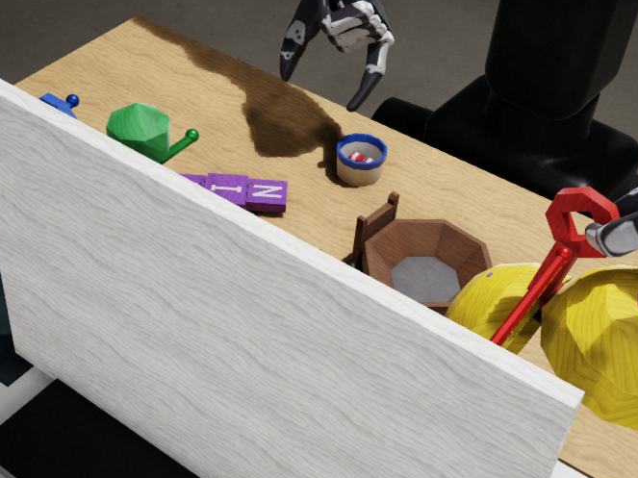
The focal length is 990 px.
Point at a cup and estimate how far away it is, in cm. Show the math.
Location: (364, 174)
Edge pixels: (361, 133), (361, 186)
Size in pixels = 186 - 133 = 53 px
True size ≈ 5.4 cm
Depth = focal length * true size / size in pixels = 990 * 5.4 / 53 = 100.9 cm
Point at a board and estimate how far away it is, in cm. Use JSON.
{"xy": [270, 445], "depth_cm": 60.1}
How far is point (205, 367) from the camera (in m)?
0.600
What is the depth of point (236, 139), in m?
0.993
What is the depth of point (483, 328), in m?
0.608
